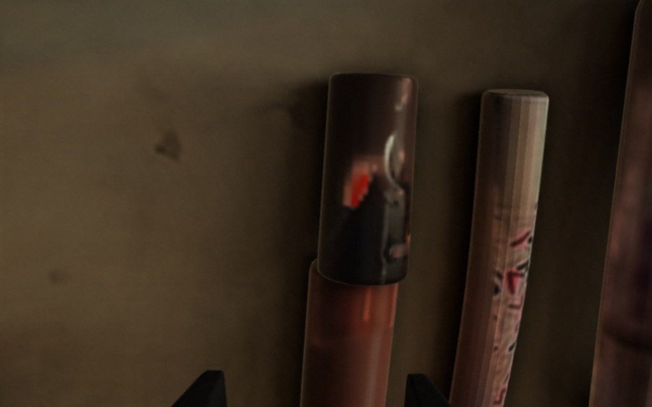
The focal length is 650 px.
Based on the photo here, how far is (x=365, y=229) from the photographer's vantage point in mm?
127

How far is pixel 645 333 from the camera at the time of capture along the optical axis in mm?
139

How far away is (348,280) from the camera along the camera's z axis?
129 millimetres

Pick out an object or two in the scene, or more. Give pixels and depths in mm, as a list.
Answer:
- tube (497, 330): 146 mm

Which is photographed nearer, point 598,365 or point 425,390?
point 425,390

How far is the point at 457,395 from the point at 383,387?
0.069 ft

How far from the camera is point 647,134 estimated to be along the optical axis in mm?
133

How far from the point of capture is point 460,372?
153 mm

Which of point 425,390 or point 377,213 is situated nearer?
point 425,390

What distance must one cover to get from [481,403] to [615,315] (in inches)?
1.43

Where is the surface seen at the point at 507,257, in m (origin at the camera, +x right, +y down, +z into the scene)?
(0.040, 0.012, 0.142)

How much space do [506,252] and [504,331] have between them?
0.75 inches

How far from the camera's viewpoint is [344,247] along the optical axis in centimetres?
12.9

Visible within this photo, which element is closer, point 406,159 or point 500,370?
point 406,159

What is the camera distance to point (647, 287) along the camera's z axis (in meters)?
0.14

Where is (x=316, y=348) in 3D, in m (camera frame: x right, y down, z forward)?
(-0.002, 0.032, 0.141)

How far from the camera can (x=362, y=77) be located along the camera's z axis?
0.12 meters

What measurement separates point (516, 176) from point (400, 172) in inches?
1.06
